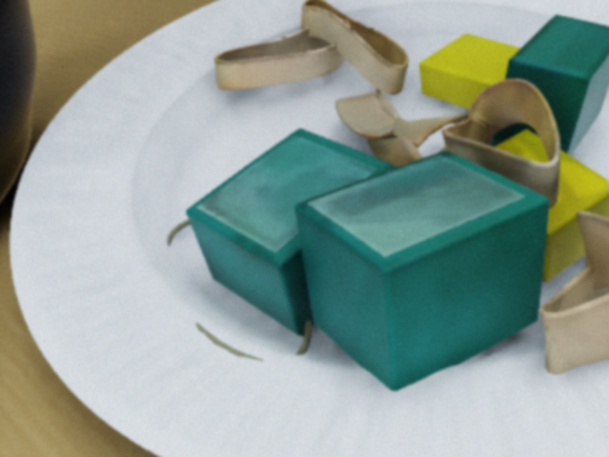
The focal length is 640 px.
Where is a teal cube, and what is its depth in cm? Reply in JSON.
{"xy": [383, 263], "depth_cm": 9.7}
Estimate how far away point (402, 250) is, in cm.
10.0
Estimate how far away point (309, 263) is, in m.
0.122
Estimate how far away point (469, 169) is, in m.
0.119
